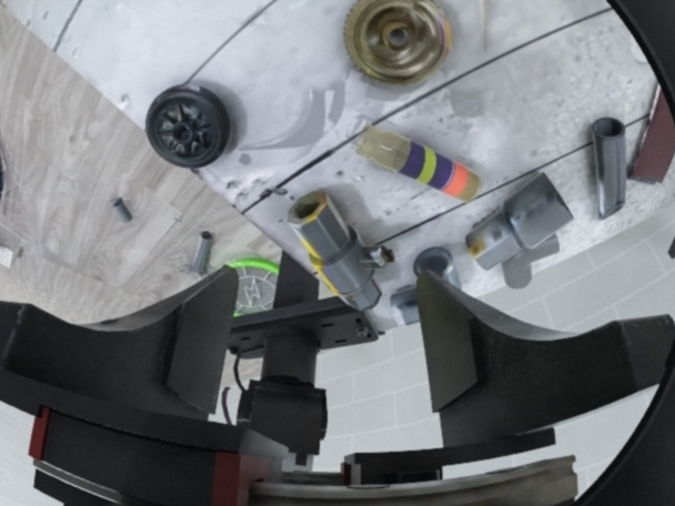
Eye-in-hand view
forward gap from fingertips along the approach axis to the grey pipe assembly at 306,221 (mm) = 58
depth reading for the bronze gear wheel at 399,59 (mm) = 150
side offset from the fingertips to the striped beige cylinder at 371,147 (mm) = 25 right
the grey reducer fitting at 496,236 forward distance from tips along the approach axis (mm) = 58
